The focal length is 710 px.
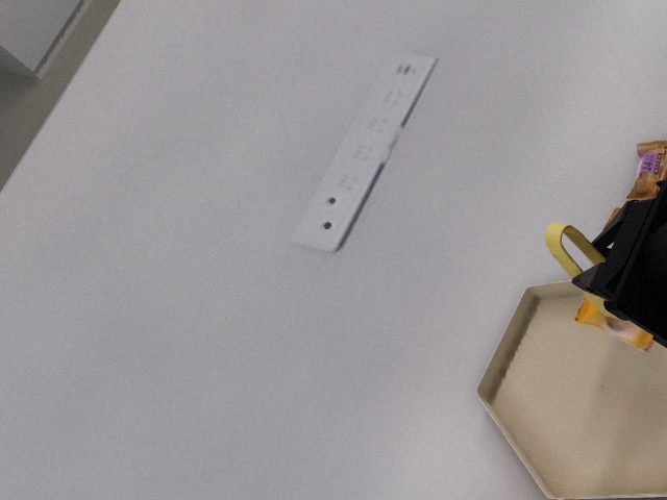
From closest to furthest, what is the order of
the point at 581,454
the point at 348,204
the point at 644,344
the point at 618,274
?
the point at 618,274, the point at 644,344, the point at 581,454, the point at 348,204

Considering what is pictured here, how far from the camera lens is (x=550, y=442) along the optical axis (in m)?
0.66

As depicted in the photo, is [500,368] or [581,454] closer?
[581,454]

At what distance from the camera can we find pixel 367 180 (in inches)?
34.40

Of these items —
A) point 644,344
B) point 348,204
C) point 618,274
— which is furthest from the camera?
point 348,204

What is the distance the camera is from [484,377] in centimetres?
68.4

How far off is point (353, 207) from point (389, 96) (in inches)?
6.40

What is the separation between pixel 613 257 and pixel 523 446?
0.26 meters

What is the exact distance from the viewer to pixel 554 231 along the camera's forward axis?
0.53m

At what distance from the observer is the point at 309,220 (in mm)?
885

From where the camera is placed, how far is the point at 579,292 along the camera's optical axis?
70.3cm

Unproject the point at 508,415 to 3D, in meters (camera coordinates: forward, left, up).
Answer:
(0.686, -0.169, -0.160)

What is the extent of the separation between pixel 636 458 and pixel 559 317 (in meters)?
0.15

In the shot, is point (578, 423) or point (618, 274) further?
point (578, 423)

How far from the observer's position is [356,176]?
0.88 metres

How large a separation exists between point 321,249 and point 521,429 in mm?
319

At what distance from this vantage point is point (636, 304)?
1.513 feet

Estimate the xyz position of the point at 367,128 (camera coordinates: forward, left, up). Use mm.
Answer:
(907, -43, 156)

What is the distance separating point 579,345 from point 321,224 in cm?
34.0

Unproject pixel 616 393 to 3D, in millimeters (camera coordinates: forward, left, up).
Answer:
(654, -262, -133)

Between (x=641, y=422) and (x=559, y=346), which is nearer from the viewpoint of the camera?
(x=641, y=422)

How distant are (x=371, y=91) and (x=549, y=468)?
1.701ft

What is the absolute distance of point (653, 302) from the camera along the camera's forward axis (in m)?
0.47
